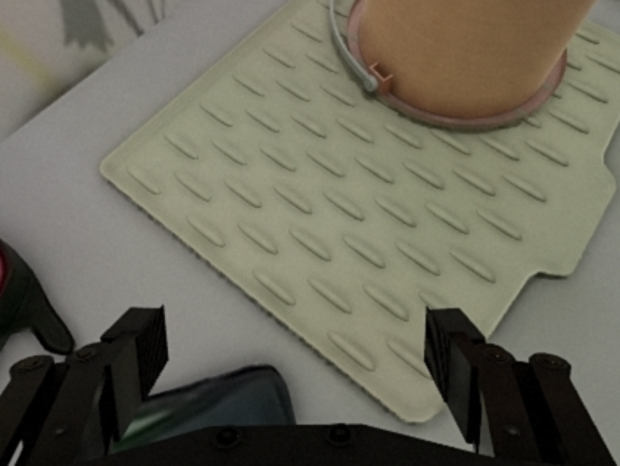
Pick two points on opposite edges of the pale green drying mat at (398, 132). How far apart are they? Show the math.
Real size ≈ 32.9 cm
Opposite edges: (263, 22), (571, 273)
Size in the image = √((571 − 263)² + (273 − 22)²) = 397 px
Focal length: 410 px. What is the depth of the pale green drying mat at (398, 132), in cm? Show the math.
Distance from the camera = focal length × real size ÷ size in the image = 410 × 32.9 ÷ 397 = 34.0 cm
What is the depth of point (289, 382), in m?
0.266
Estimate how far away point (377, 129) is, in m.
0.342
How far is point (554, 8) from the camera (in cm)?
25.7
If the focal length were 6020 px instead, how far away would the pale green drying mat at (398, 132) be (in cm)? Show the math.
Distance from the camera = focal length × real size ÷ size in the image = 6020 × 32.9 ÷ 397 = 498.9 cm
